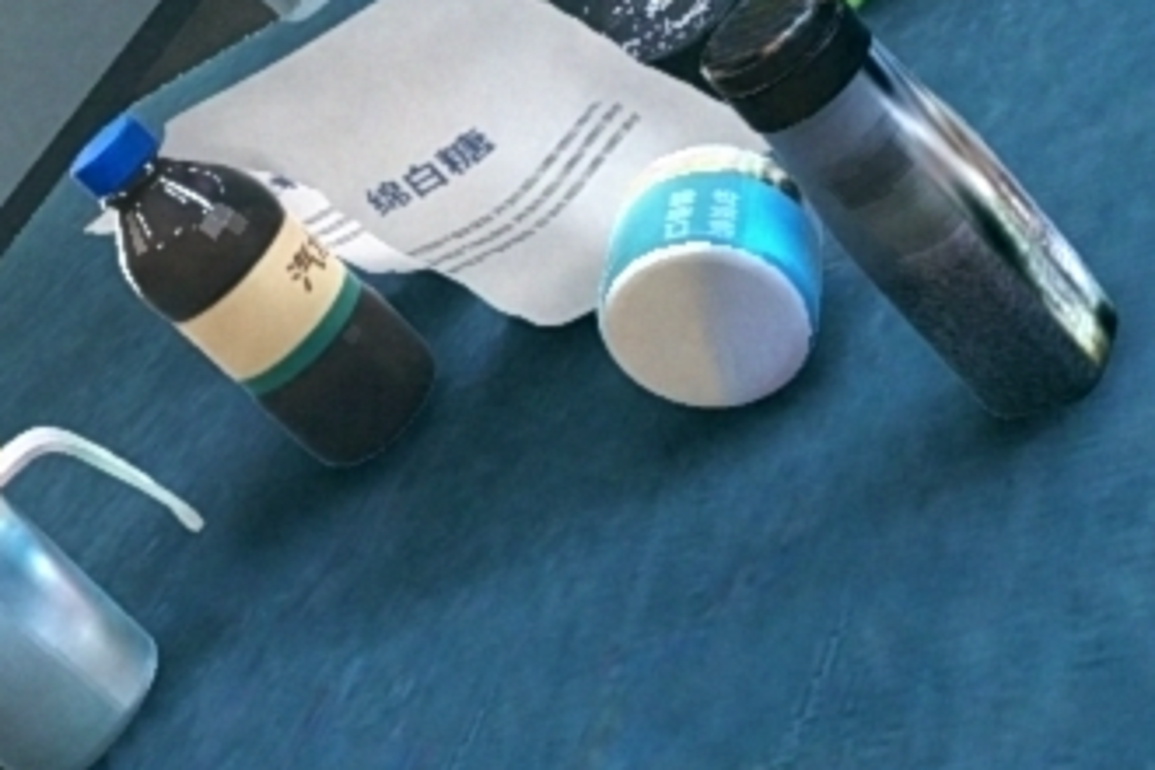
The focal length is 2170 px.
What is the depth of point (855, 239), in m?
0.54
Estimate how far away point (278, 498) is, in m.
0.84
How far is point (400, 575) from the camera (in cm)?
72.9
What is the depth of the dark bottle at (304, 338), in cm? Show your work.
Actual size ≈ 13.6 cm
Edge pixels: (135, 175), (402, 433)
Size in the image = √((402 - 135)² + (433 - 175)²) = 371 px
Distance from the camera = focal length · actual size / size in the image = 2170 · 13.6 / 371 = 79.5 cm
